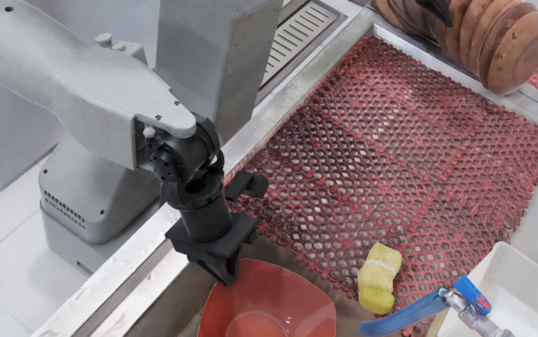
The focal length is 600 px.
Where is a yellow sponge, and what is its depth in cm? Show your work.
Position in the image: (377, 258)
Edges: (357, 274), (392, 281)
Apparent size = √((392 - 357)² + (281 - 274)²) = 36 px
Real size ≈ 5.2 cm
Distance from the camera = focal length · real size / apparent size = 600 · 5.2 / 36 = 86.7 cm
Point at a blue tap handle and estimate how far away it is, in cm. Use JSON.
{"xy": [468, 288], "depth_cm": 54.9}
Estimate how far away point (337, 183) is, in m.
1.003
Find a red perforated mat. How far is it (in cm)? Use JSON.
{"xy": [402, 167], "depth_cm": 105.5}
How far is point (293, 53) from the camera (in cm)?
246.5
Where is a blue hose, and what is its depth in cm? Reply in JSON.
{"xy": [385, 325], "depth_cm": 63.6}
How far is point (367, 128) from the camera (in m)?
1.097
